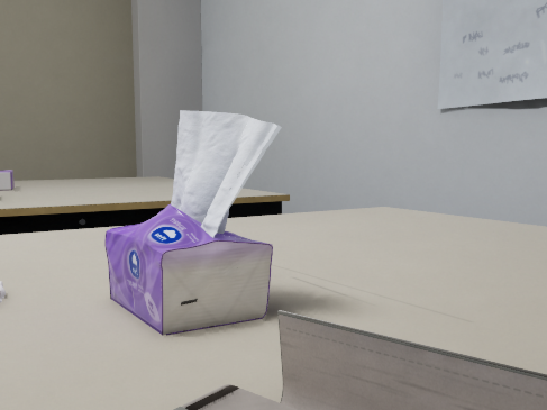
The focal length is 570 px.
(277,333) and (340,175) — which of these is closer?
(277,333)

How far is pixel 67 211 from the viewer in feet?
4.345

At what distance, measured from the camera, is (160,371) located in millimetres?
341

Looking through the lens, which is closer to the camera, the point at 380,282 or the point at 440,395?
the point at 440,395

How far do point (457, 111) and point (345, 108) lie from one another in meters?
0.514

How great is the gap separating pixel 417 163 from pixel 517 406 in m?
1.650

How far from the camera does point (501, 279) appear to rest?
57.5 cm

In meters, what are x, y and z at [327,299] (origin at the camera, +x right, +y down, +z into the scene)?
(0.047, 0.083, 0.501)

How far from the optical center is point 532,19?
4.703 ft

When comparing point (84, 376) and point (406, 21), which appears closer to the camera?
point (84, 376)

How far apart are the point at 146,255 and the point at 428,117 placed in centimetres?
146.7

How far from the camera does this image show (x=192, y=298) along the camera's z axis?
1.359ft

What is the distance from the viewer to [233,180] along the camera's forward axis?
0.447m

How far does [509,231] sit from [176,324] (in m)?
0.656

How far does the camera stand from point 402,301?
493 mm

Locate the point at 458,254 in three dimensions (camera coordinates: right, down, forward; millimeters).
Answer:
(230, 61, 709)

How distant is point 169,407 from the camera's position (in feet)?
0.964
